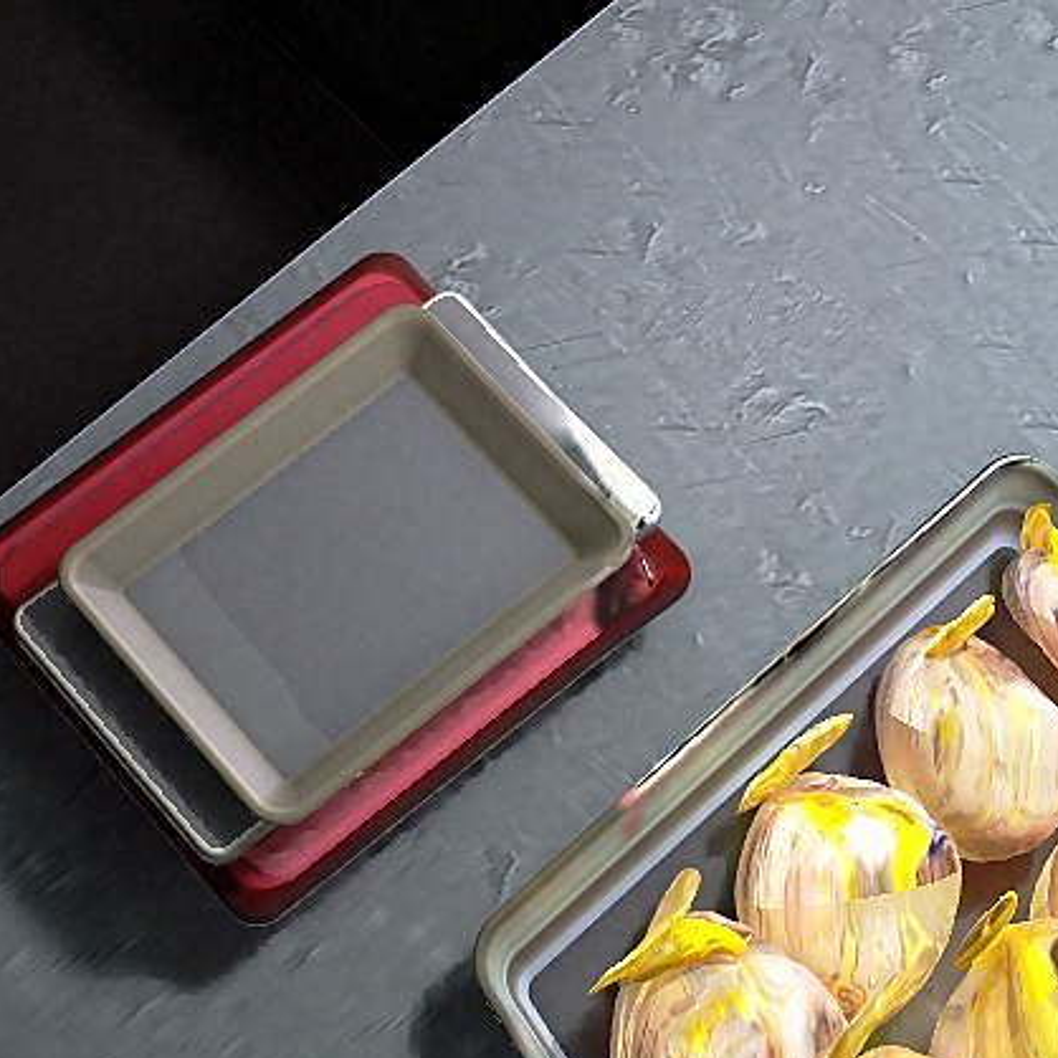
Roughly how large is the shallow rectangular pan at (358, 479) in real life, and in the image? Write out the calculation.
Physical span: about 27.2 cm
Edges: (158, 706), (526, 413)
Apparent span = sqrt((526 - 158)^2 + (706 - 413)^2) = 470 px
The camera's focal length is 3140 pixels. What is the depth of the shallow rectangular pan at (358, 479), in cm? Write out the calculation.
Distance = focal length * physical span / apparent span = 3140 * 27.2 / 470 = 181.7 cm
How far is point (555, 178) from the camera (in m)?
2.042
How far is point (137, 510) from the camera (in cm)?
178.9
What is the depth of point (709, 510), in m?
1.962
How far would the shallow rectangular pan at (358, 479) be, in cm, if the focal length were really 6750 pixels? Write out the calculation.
Distance = focal length * physical span / apparent span = 6750 * 27.2 / 470 = 390.6 cm
